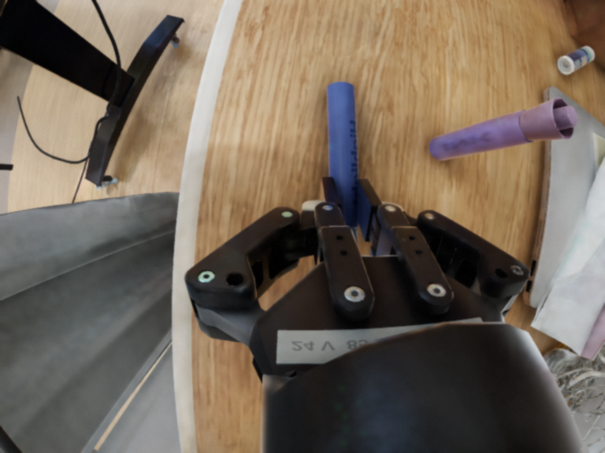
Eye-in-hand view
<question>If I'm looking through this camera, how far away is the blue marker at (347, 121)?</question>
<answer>around 161 millimeters</answer>
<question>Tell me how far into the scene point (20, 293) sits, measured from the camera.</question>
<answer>around 155 millimeters</answer>
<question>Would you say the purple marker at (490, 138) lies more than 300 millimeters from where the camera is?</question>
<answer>no</answer>
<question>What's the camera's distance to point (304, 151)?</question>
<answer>around 186 millimeters</answer>
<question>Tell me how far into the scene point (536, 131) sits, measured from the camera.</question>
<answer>around 90 millimeters</answer>
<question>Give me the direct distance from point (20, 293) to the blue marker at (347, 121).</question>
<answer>around 296 millimeters</answer>
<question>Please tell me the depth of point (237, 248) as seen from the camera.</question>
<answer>around 99 millimeters</answer>
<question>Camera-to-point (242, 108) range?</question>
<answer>around 180 millimeters</answer>
